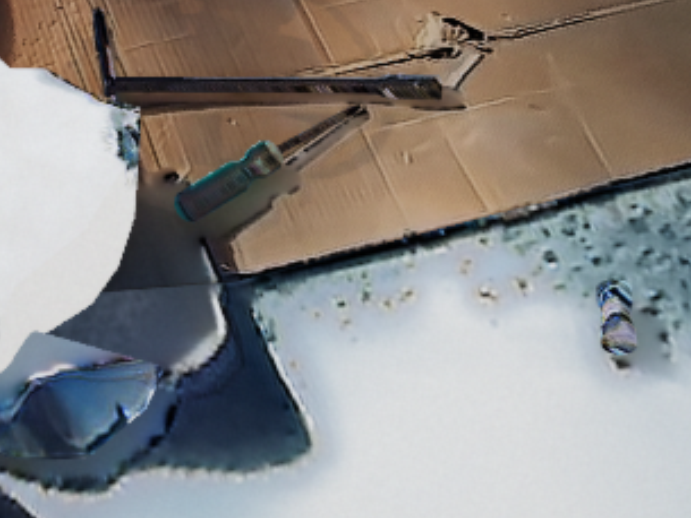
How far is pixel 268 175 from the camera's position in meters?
1.392

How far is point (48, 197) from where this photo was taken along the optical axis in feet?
4.098

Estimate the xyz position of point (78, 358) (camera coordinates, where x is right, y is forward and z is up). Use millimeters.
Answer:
(-206, 1273, -77)

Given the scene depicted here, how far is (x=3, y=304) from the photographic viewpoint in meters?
1.227

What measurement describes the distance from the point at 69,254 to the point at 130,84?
0.762 ft

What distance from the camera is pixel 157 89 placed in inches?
56.28

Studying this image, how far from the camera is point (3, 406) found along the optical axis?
124.1 cm

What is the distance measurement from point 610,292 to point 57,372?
0.444 metres

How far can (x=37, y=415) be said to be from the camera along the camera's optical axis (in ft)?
4.064

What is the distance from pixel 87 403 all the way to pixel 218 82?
0.332m

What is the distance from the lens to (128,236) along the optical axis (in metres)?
1.346

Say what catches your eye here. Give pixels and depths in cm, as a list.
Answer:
- green tool handle [232, 186]: 136.7 cm

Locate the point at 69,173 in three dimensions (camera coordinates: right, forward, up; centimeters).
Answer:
(-21.0, 125.1, 6.5)

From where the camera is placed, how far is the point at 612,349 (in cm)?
134.1
